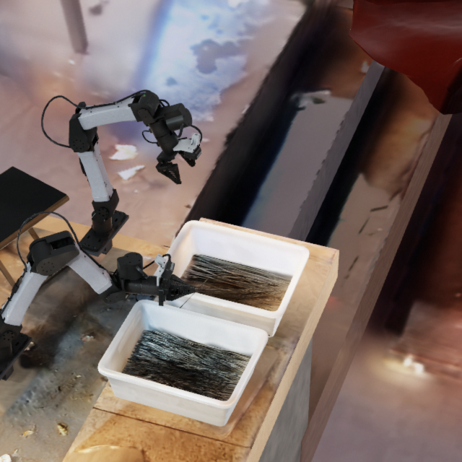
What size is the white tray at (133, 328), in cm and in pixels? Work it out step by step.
True size: about 41.1 cm
Edge pixels: (112, 341), (248, 380)
Size in the image = sqrt((248 - 112)^2 + (380 - 341)^2) = 141 px
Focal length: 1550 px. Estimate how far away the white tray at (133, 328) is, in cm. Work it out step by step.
Distance = focal length * true size / size in the image = 1550 * 41.1 / 141 = 451.8 cm
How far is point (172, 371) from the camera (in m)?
4.41
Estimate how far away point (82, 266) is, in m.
4.37
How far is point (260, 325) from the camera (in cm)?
455.9
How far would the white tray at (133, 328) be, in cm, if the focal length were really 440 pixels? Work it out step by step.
Distance = focal length * true size / size in the image = 440 * 41.1 / 141 = 128.3 cm
